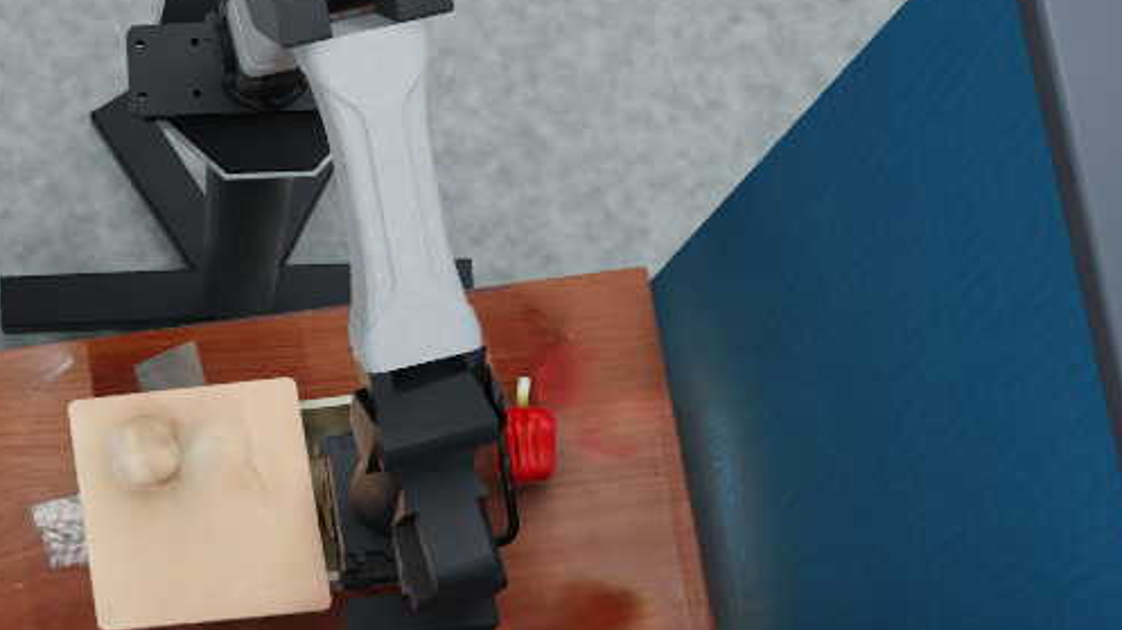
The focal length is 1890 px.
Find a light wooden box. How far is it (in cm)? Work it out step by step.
Pixel: (206, 549)
Opposite edges: (185, 388), (214, 620)
Apparent size = sqrt((214 - 185)**2 + (620 - 388)**2) = 234 px
Actual size ~ 15.8 cm
Depth = focal length * actual size / apparent size = 1890 * 15.8 / 234 = 127.6 cm
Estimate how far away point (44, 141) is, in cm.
221.3
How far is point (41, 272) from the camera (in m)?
2.19
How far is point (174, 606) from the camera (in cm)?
125.6
